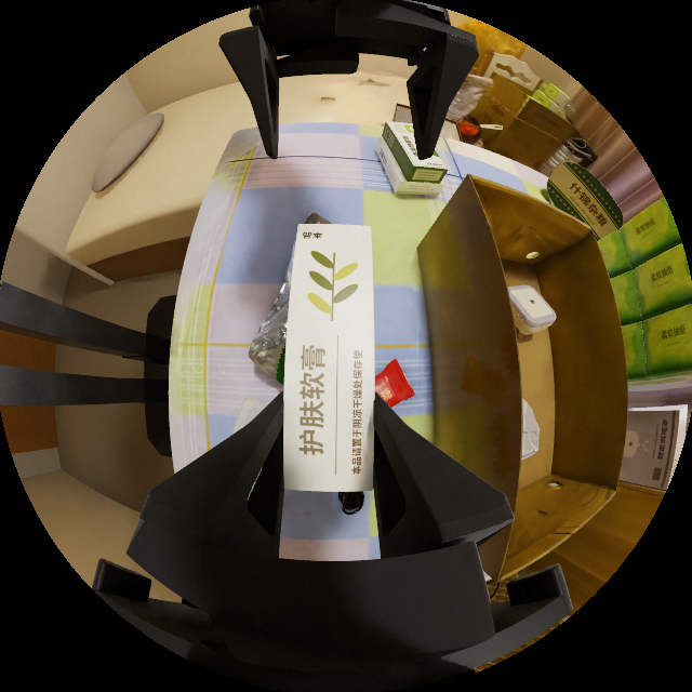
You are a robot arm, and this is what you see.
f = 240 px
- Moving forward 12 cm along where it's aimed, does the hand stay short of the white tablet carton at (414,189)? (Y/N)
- Y
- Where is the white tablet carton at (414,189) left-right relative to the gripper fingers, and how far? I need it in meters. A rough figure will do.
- 0.11 m right
